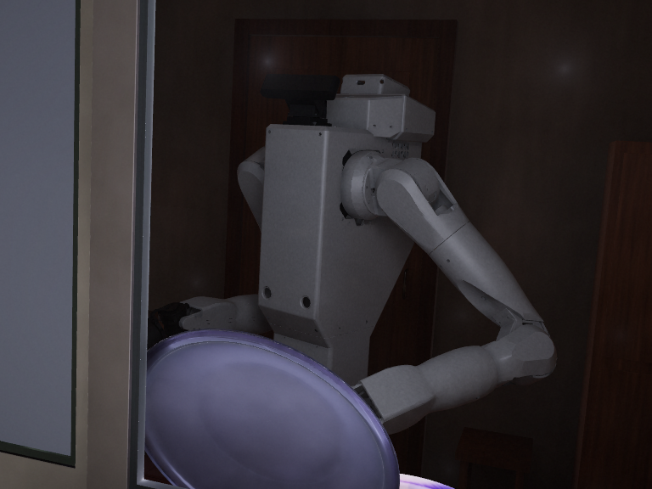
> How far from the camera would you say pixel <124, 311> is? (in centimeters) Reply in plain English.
Its depth is about 65.6 cm.
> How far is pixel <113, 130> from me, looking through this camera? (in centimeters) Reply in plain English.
Roughly 63.8 cm from the viewpoint.
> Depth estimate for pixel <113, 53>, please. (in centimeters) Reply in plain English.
That's 63.0 cm.
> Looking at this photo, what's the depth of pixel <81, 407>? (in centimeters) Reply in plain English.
71.0 cm from the camera.
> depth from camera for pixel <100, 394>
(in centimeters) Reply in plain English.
Roughly 67.4 cm.
